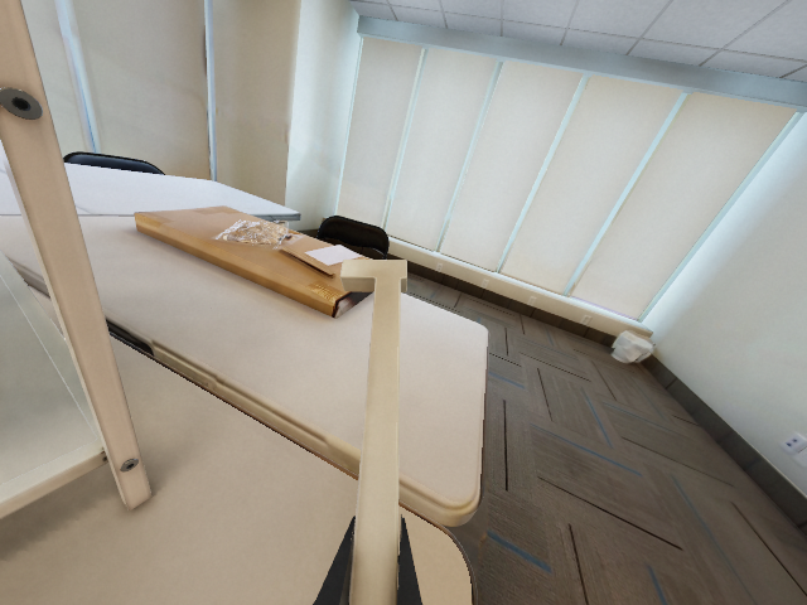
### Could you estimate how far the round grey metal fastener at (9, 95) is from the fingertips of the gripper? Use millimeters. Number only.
232

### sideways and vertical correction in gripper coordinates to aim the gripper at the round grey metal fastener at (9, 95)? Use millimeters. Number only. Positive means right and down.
-155, -167

